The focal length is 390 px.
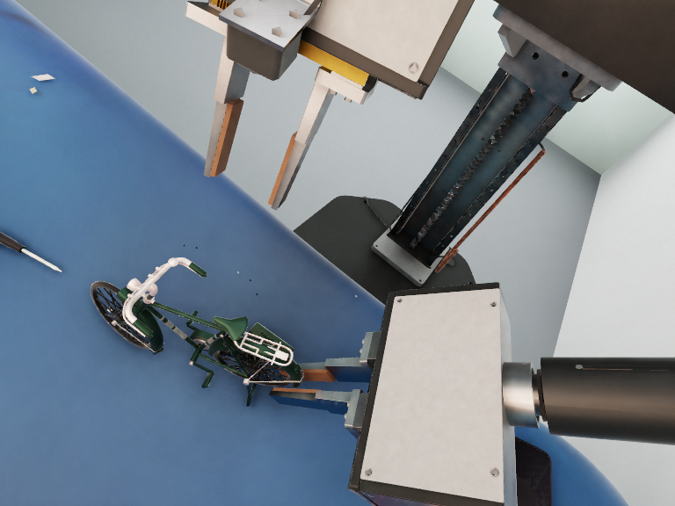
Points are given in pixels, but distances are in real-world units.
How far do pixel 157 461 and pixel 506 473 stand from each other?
0.24 meters

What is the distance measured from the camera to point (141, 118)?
1.585 feet

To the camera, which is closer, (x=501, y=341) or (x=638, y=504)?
(x=501, y=341)

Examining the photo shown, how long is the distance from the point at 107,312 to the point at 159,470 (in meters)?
0.14

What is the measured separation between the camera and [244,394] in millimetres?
339

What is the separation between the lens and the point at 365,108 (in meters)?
2.08

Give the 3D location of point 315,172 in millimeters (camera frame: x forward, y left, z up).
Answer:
(1670, 92, 342)

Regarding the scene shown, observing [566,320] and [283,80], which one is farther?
[283,80]

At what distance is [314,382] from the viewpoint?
362mm

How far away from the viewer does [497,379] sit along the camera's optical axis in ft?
0.75

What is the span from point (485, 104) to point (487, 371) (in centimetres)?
64.4

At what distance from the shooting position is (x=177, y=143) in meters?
0.48

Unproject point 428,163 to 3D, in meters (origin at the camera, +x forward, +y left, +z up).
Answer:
(1.961, -0.455, 0.446)

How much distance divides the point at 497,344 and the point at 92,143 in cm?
45.5

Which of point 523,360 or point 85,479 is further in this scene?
point 523,360

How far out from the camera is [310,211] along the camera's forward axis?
1.53 metres

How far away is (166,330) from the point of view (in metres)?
0.35
